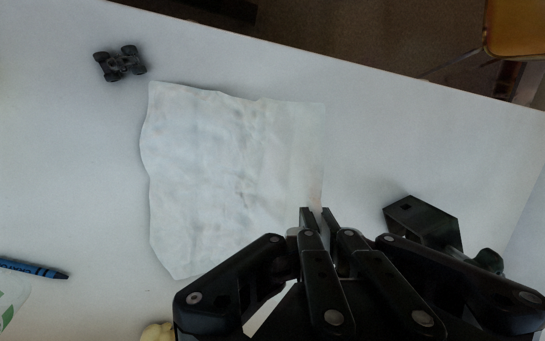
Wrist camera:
estimated depth of the small black wheeled toy located at (129, 56)	216 millimetres
tool tip to the blue crayon along axis	64 millimetres
TCP correction for the blue crayon	307 millimetres to the left; 78 millimetres down
lateral and vertical gripper move to the small black wheeled toy located at (129, 56)	158 millimetres to the left; 125 millimetres up
